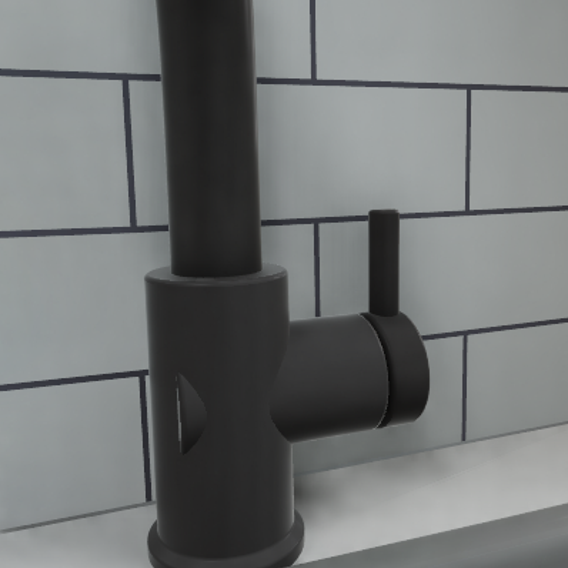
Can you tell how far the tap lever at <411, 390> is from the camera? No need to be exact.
around 0.16 metres
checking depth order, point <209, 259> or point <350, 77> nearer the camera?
point <209, 259>
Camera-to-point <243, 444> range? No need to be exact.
around 0.14 metres
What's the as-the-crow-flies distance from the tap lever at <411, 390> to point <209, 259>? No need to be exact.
around 0.06 metres
